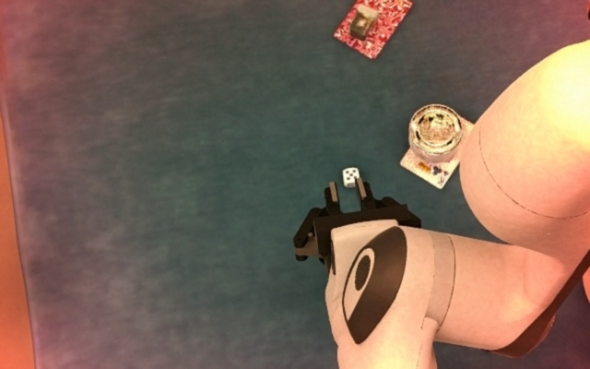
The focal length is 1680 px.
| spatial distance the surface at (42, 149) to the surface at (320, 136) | 0.3 m |
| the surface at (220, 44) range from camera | 1.9 m |
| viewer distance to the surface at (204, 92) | 1.9 m |
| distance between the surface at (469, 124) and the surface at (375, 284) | 0.5 m |
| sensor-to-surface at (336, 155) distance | 1.9 m |
